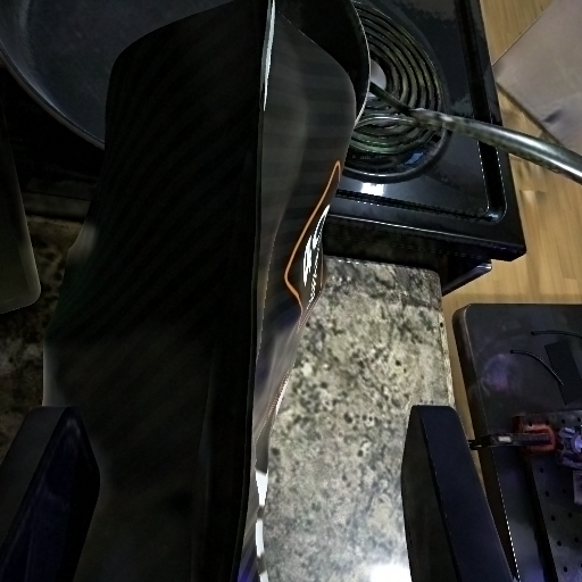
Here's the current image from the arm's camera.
<question>Want to know: point (264, 333) or point (38, 370), nearer the gripper tips?</question>
<answer>point (264, 333)</answer>
<question>Is point (125, 81) within a radius of 20 cm around the gripper fingertips? Answer yes or no.</question>
<answer>yes</answer>
